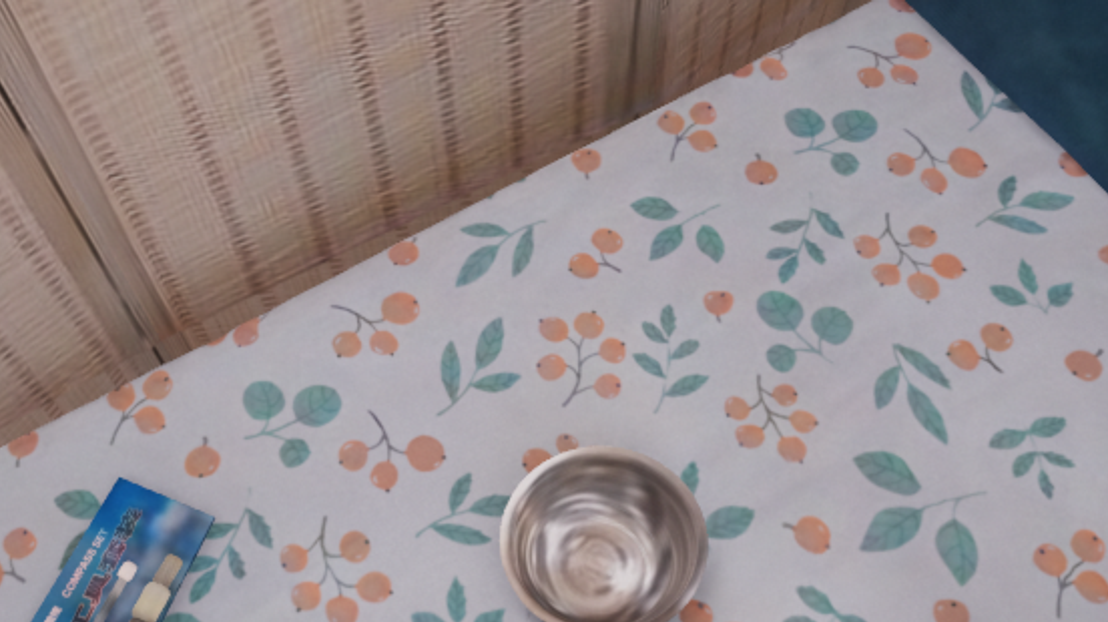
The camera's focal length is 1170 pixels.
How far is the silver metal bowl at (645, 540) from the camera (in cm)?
72.8
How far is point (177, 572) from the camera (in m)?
0.798
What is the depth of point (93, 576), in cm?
80.0
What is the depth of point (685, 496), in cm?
74.7
